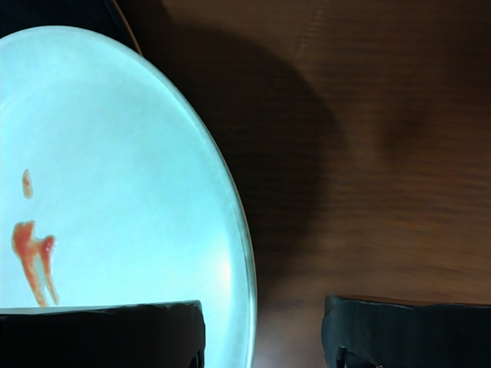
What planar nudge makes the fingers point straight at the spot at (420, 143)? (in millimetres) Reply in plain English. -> To aim the arm at the spot at (420, 143), jog it 68 millimetres right and 51 millimetres up.
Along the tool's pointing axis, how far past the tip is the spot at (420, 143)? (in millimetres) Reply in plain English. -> Measured along the approach axis, the fingertips are short of the spot at (420, 143) by 55 millimetres.
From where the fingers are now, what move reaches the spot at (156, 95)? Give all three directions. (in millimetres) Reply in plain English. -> The end effector reaches the spot at (156, 95) with its fingertips after moving 38 millimetres left, 67 millimetres up and 43 millimetres forward.
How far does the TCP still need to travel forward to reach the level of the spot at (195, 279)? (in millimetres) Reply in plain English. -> In the pointing direction, the distance still to close between the jaws and the spot at (195, 279) is 39 millimetres.
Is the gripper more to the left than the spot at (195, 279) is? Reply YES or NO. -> NO
